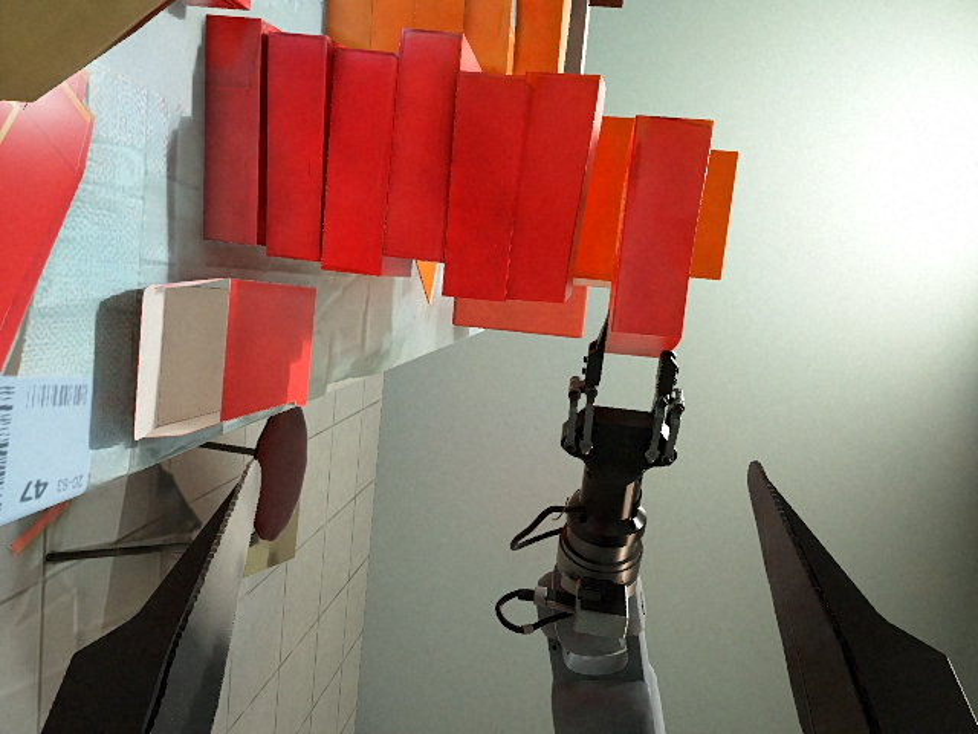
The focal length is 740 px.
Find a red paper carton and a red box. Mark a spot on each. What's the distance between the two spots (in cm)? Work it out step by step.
Red paper carton: at (182, 358), depth ≈ 52.6 cm
Red box: at (662, 268), depth ≈ 49.7 cm
Gap across the image ≈ 34.0 cm
Depth gap = 52.6 - 49.7 = 2.9 cm
Straight-line distance = sqrt(gap across the image^2 + depth gap^2) = sqrt(34.0^2 + 2.9^2) = 34.1 cm
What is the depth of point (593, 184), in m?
0.702
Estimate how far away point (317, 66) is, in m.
0.508
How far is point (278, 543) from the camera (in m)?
1.515
